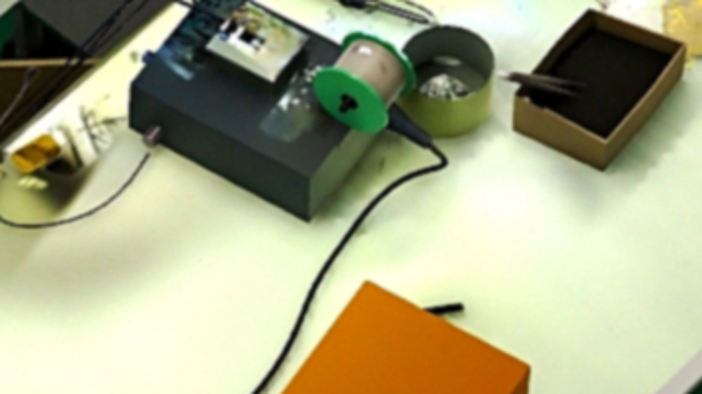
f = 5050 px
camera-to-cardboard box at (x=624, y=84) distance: 4.62 m
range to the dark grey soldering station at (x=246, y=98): 4.55 m
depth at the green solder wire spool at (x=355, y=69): 4.49 m
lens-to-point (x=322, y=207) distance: 4.57 m
